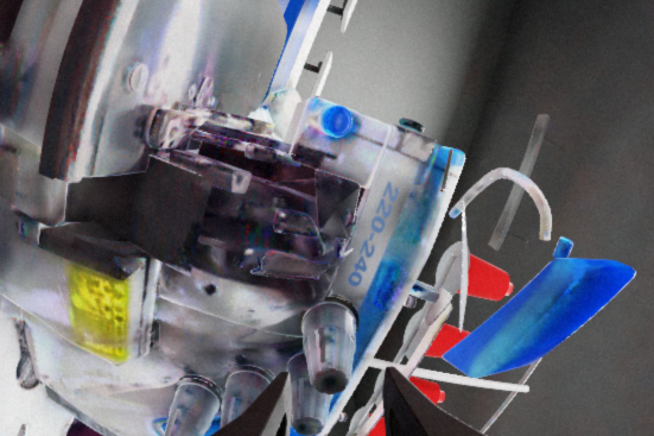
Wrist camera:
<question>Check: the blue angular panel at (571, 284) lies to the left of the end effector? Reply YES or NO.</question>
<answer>NO</answer>
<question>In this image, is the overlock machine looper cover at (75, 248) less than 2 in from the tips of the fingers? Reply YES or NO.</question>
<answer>NO</answer>
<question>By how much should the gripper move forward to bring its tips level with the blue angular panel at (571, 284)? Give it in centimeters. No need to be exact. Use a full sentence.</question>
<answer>The forward distance from the fingertips along the gripper's axis to the blue angular panel at (571, 284) is 4 cm.</answer>
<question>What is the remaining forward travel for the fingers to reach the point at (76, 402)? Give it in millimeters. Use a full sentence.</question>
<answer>Along the gripper's pointing direction, the point at (76, 402) lies ahead of the fingertips by 38 mm.</answer>
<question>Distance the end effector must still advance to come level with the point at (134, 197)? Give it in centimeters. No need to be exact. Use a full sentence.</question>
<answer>The axial distance from the jaws to the point at (134, 197) is 3 cm.</answer>
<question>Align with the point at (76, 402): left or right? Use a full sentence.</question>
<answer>For alignment with the point at (76, 402), the direction of travel is left.</answer>
